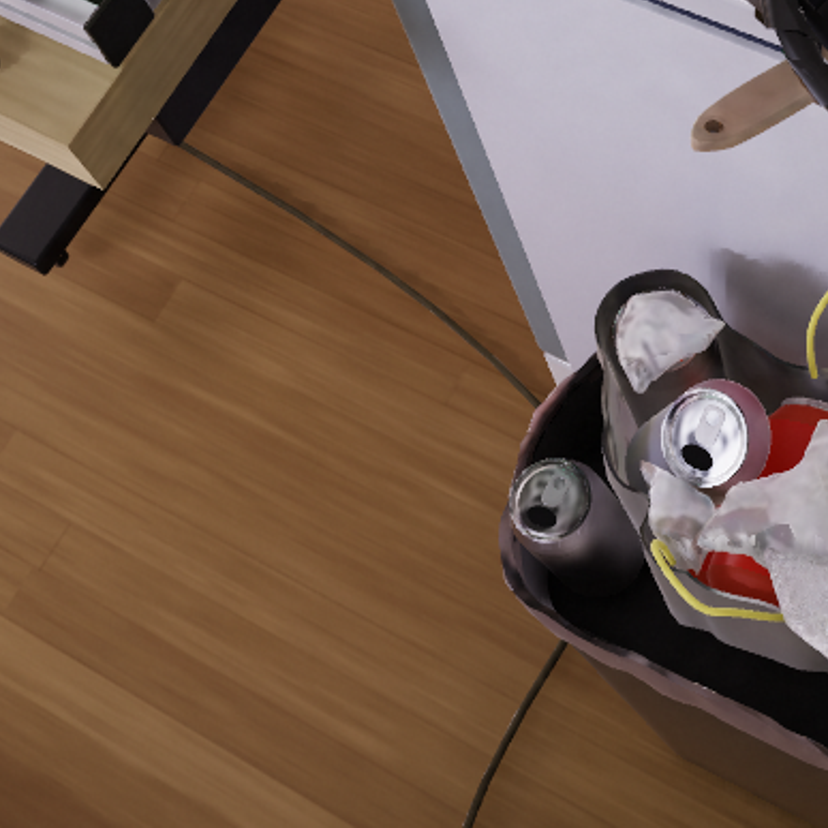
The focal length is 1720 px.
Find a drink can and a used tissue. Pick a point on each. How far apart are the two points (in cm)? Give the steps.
Drink can: at (563, 497), depth ≈ 109.3 cm
Used tissue: at (796, 531), depth ≈ 89.5 cm
Offset across the image ≈ 11.6 cm
Depth offset = 109.3 - 89.5 = 19.8 cm
Straight-line distance = √(offset across the image² + depth offset²) = √(11.6² + 19.8²) = 22.9 cm
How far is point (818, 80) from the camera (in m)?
0.433
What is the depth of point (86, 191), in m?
1.822
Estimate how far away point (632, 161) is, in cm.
102.3
